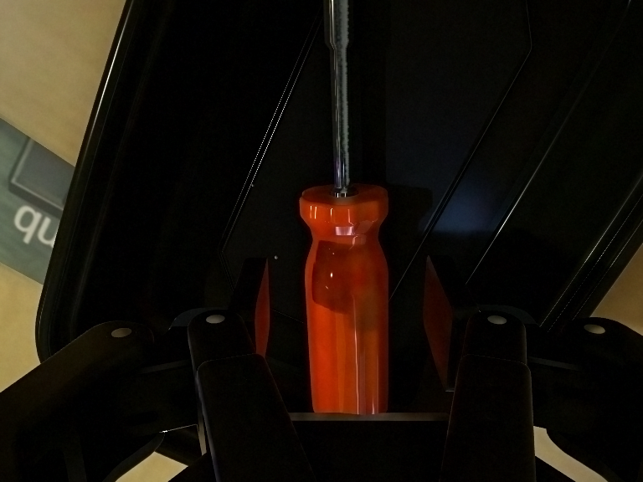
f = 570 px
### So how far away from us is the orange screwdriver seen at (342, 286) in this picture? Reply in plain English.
The image puts the orange screwdriver seen at (342, 286) at a depth of 7.1 in.

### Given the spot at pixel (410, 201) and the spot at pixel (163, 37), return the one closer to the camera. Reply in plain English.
Between the spot at pixel (410, 201) and the spot at pixel (163, 37), the lens is nearest to the spot at pixel (163, 37).

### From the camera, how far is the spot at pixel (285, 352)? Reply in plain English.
The z-distance from the camera to the spot at pixel (285, 352) is 8.7 in.

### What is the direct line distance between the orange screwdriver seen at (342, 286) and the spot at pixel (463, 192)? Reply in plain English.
The distance from the orange screwdriver seen at (342, 286) to the spot at pixel (463, 192) is 2.2 in.

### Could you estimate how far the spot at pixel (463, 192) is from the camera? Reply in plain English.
The estimated depth of the spot at pixel (463, 192) from the camera is 7.7 in.

